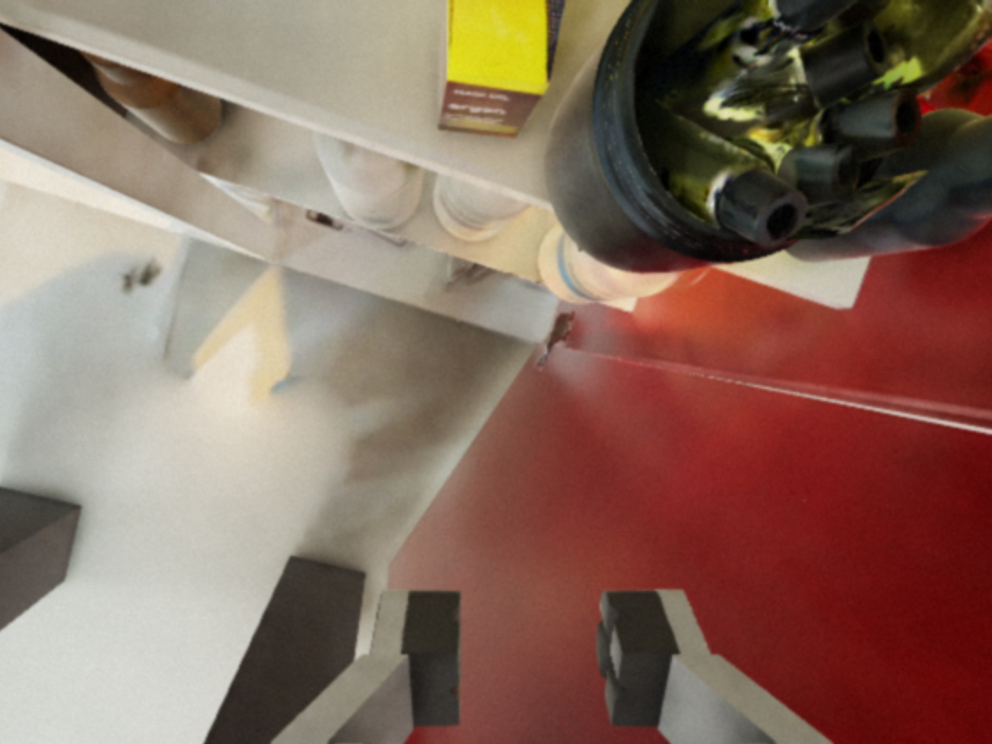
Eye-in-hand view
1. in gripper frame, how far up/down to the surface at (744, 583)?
In the gripper frame, the vertical correction needed to align with the surface at (744, 583) is 129 millimeters down.
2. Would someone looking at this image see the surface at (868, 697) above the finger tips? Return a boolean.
False.
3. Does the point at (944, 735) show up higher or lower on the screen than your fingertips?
The point at (944, 735) is lower in the image.
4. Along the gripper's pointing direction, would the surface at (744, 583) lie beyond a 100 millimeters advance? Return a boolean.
true
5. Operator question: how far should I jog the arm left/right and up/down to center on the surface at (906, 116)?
Translate 141 millimeters to the right and 81 millimeters up.
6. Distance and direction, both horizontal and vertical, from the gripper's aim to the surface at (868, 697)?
Adjust 131 millimeters to the right and 104 millimeters down.
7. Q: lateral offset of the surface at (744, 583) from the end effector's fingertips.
Best guess: 123 millimeters to the right.
